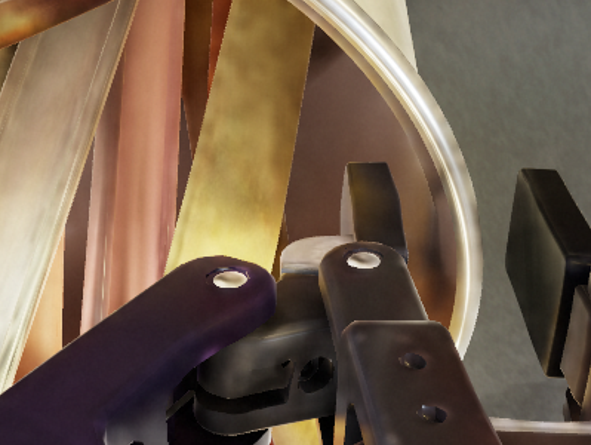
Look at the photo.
Input: Using depth, how far is the point at [357, 301] from the point at [351, 294]? Answer in a sentence.
Output: Between the point at [357, 301] and the point at [351, 294], the distance is 2 millimeters.
Input: What is the true 3D distance from the point at [187, 218] to the point at [495, 343]? Answer in a sentence.
Output: From the point at [187, 218] to the point at [495, 343] it is 245 millimeters.
Input: Depth of the point at [351, 294] from the viewer? Answer in a sentence.
Output: The point at [351, 294] has a depth from the camera of 116 millimeters.
Input: Which sits in front relative to the camera, the point at [502, 181] or the point at [187, 218]? Answer in a sentence.
Output: Of the point at [502, 181] and the point at [187, 218], the shallower in depth is the point at [187, 218].
